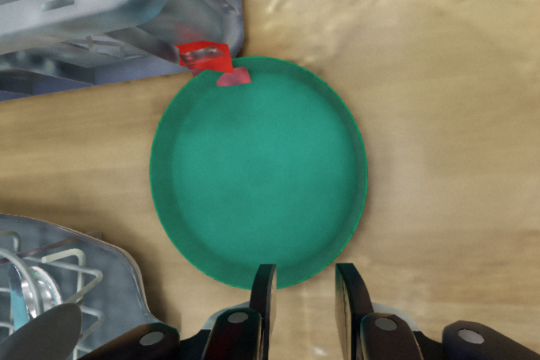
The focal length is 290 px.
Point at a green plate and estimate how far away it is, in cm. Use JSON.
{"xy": [252, 166], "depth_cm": 25.0}
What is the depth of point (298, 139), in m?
0.241
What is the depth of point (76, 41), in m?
0.218
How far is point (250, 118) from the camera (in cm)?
25.1
